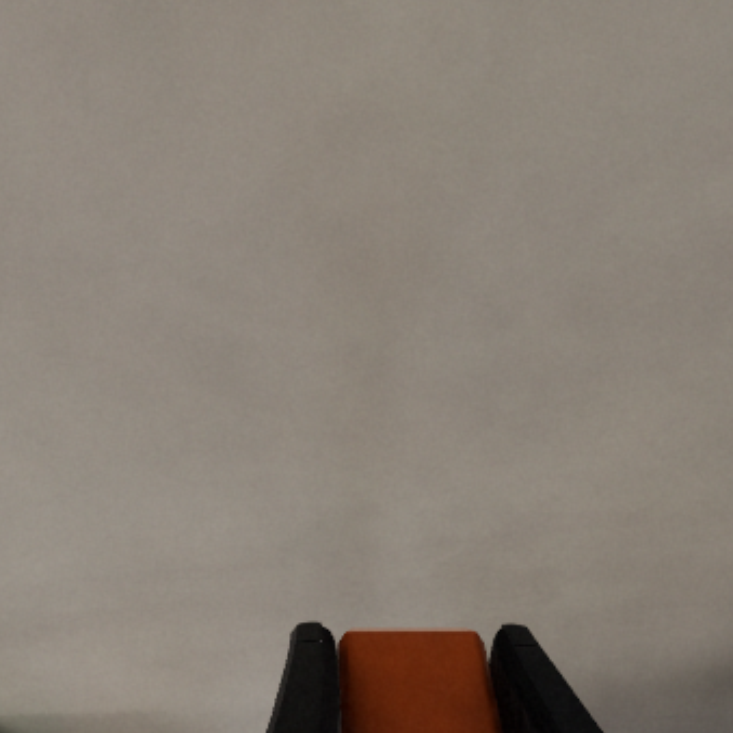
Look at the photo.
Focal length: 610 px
> From the camera's viewpoint, is point (500, 50) closer in than point (509, 362)? Return a boolean.
True
> From the camera's viewpoint, is point (571, 290) closer in than point (37, 109)? Return a boolean.
False
> Quick one: depth of point (515, 247)?
About 0.097 meters
> Checking: how far is point (461, 254) from my camera right now?
About 0.098 meters
> Length of the straight line joining point (37, 109) and point (509, 362)?
About 0.087 meters
